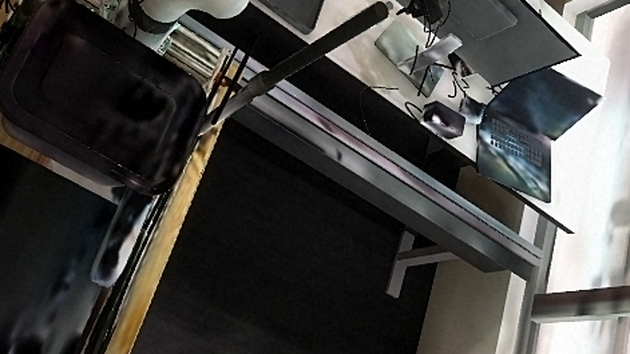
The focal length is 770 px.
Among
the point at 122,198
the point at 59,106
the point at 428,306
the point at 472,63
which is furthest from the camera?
the point at 428,306

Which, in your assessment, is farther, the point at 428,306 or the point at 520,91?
the point at 428,306

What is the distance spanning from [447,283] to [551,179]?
0.726 m

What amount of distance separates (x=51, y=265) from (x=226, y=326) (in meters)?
1.122

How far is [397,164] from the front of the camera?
2.457 meters

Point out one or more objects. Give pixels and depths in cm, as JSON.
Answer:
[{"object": "open laptop", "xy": [503, 148], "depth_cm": 251.4}, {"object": "small black box", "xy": [447, 119], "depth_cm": 232.0}, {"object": "dark grey rectangular panel", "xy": [526, 44], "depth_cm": 217.3}]

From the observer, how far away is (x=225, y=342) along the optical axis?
2635 mm

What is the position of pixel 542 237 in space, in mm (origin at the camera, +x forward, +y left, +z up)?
(2985, -881, -234)

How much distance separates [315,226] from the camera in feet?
9.691

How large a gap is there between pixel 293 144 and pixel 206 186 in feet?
1.392

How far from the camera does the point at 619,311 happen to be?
253.8 centimetres

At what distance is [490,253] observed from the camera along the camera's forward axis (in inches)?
104.28

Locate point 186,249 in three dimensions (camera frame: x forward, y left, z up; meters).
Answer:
(2.625, 0.443, -0.249)

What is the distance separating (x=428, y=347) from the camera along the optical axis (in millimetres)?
3072

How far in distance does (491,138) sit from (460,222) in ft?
1.009

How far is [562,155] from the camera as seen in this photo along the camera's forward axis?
2.710 metres

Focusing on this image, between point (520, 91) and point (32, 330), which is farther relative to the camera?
point (520, 91)

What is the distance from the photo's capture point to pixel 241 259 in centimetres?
273.9
